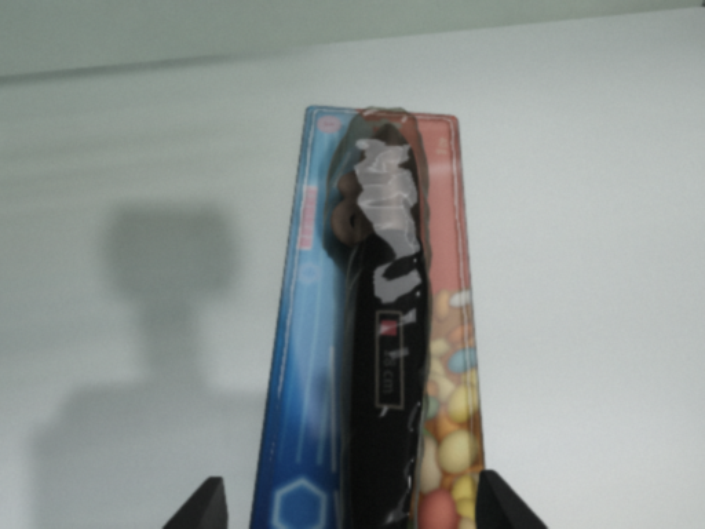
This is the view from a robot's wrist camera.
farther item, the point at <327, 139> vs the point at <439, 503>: the point at <327, 139>
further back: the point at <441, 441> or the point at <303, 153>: the point at <303, 153>
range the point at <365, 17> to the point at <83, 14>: 13.8 cm
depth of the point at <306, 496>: 18.0 cm
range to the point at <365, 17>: 30.1 cm
